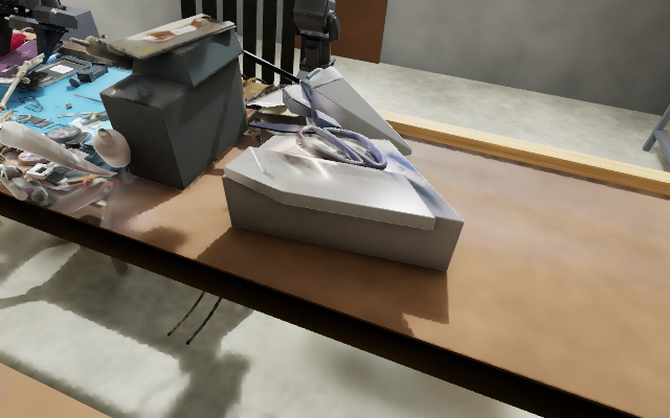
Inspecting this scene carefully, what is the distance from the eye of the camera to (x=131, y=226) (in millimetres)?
491

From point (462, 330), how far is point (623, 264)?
0.253 m

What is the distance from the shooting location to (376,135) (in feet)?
2.006

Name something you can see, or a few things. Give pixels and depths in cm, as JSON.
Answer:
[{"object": "phone panel", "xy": [146, 43], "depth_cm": 52.3}, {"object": "grey wedge-shaped box", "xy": [331, 100], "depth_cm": 57.1}, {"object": "dark grey soldering station", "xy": [195, 118], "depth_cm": 55.7}, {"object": "grey angular block", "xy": [250, 168], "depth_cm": 43.9}]

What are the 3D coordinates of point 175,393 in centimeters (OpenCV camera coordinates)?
(-43.4, 50.2, 108.5)

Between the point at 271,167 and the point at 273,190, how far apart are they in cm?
3.8

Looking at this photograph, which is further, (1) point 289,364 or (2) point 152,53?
(1) point 289,364

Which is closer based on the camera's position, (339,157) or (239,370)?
(339,157)

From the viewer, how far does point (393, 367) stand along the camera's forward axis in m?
1.183

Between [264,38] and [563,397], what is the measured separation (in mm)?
1250

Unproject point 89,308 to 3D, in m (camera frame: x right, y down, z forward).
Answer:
(-0.783, 0.319, 1.274)

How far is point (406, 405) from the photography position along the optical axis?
109.7 cm

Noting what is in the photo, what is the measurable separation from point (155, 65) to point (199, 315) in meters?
0.940

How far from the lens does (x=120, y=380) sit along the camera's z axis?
3.616 ft

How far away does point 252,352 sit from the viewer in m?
1.192

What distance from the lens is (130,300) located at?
130.8cm

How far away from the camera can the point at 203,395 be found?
1085mm

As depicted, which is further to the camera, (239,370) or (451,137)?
(239,370)
